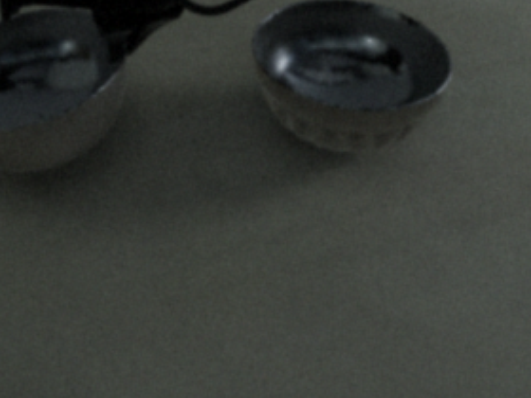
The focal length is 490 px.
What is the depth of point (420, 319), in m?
0.252
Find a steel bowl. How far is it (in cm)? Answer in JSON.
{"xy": [389, 65], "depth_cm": 38.2}
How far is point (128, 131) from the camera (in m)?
0.337
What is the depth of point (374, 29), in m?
0.382
